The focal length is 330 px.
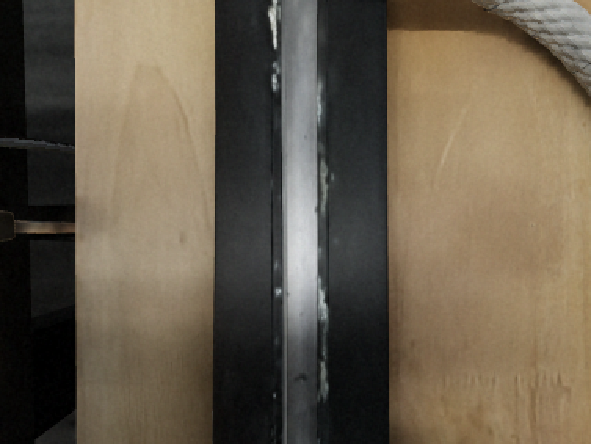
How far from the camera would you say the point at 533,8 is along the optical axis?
0.121m

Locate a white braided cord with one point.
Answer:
(535, 11)

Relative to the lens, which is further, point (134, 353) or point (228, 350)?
point (134, 353)

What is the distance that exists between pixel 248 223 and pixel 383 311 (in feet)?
0.203

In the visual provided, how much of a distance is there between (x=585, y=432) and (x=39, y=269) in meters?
1.158

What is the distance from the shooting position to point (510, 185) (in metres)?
0.141

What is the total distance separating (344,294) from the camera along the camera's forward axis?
0.411ft

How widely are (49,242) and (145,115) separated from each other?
0.999 m

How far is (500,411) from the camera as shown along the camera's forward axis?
5.51 inches

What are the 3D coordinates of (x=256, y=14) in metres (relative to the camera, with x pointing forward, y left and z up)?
(0.131, 0.014, 0.080)

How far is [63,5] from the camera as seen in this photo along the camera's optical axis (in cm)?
96.5

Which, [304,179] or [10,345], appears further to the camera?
[10,345]

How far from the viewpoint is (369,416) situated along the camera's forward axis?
0.123 m

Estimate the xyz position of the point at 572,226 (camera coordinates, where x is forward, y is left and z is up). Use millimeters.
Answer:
(137, -125, -2)

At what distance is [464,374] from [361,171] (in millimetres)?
103

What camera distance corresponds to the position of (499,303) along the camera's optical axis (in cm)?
14.1

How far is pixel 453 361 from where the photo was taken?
143 mm
